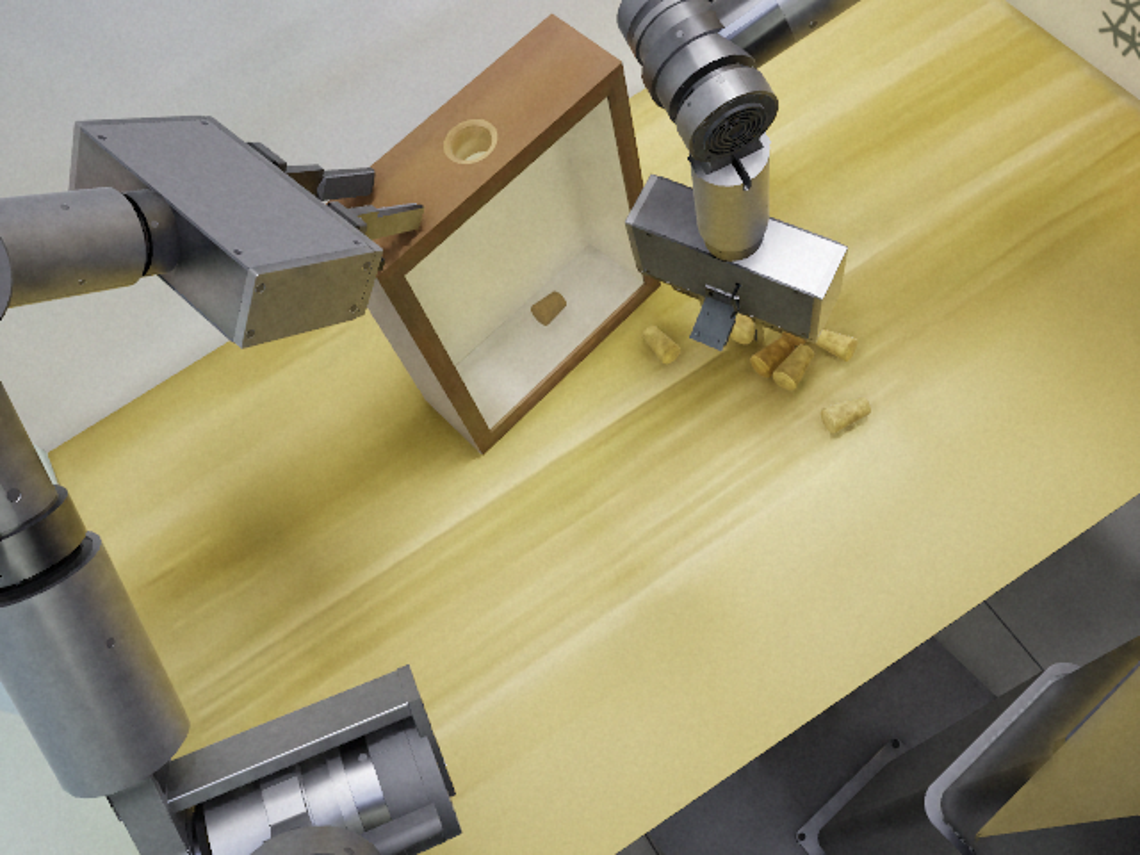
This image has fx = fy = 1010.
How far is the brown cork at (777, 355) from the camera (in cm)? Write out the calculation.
Physical size ≈ 3.9 cm
Edges: (755, 370), (794, 344)
Size in the image = √((794 - 755)² + (370 - 344)²) = 47 px
Distance = focal length × physical size / size in the image = 1010 × 3.9 / 47 = 83.8 cm
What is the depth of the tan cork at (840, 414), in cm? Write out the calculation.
Physical size ≈ 4.1 cm
Edges: (823, 423), (869, 400)
Size in the image = √((869 - 823)² + (423 - 400)²) = 51 px
Distance = focal length × physical size / size in the image = 1010 × 4.1 / 51 = 81.2 cm
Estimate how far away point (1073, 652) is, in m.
1.44
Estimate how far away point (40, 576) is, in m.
0.41
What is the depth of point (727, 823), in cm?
136.8
